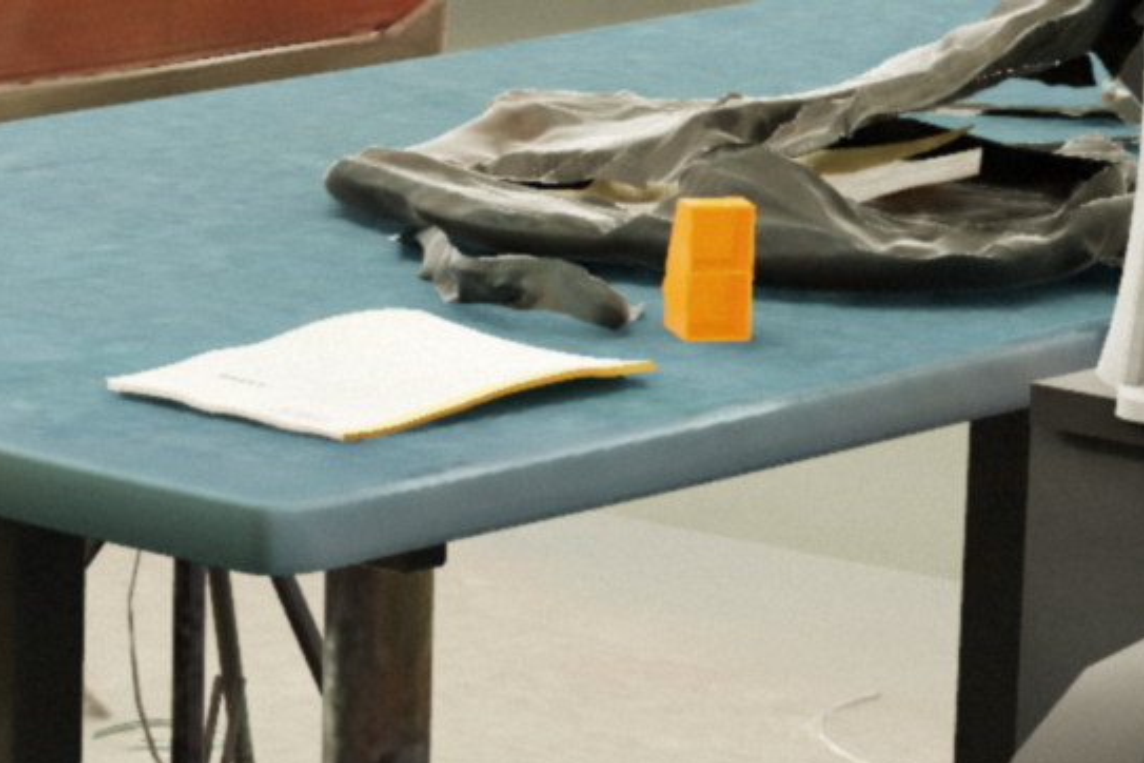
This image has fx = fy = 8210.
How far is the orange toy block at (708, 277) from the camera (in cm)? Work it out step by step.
True span ~ 6.6 cm
Edges: (708, 198), (708, 340)
Apparent span = 340 - 198 = 142 px
Depth = focal length * true span / apparent span = 8210 * 6.6 / 142 = 381.6 cm
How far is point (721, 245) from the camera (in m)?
3.812
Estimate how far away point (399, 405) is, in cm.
359.6
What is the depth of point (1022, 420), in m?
4.425
